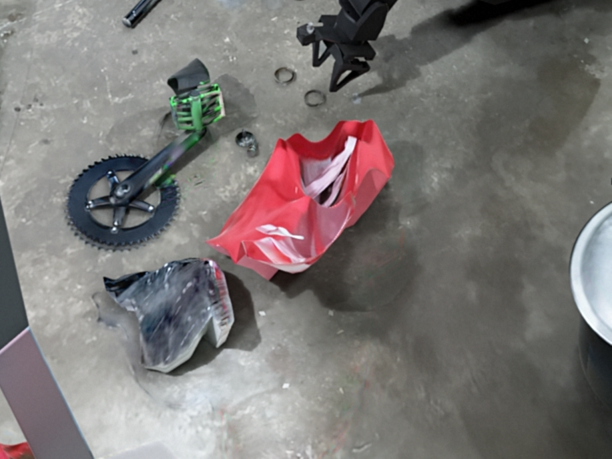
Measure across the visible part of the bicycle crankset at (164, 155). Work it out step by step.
Actual size ~ 33.1 cm
Opposite edges: (86, 237), (221, 96)
Size in the image = sqrt((221 - 86)**2 + (237 - 96)**2) = 195 px
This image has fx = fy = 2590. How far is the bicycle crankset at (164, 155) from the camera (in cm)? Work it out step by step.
Distance from the camera = focal length * actual size / size in the image = 2590 * 33.1 / 195 = 439.6 cm
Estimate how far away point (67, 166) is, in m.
4.419
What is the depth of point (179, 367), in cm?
416.5
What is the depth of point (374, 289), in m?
4.235
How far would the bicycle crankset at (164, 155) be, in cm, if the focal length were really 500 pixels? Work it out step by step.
Distance from the camera = focal length * actual size / size in the image = 500 * 33.1 / 195 = 84.9 cm
